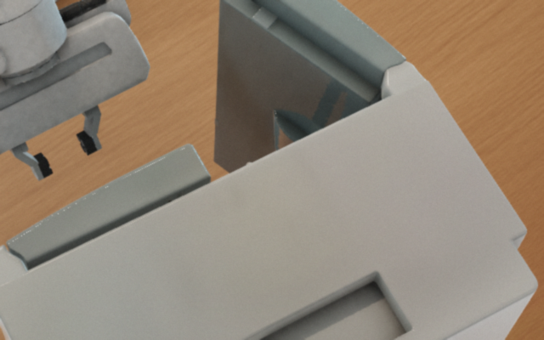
Depth of the point at <263, 127> from the viewer in millimeters? Answer in JSON.
Answer:
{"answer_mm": 1350}
What's the 3D distance the point at <192, 156> to the point at <263, 127> in millimeters? Answer in JSON.
Answer:
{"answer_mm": 245}
How far off is the point at <279, 195> from whoever took this picture in millimeters? Answer in JSON.
Answer:
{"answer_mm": 1103}
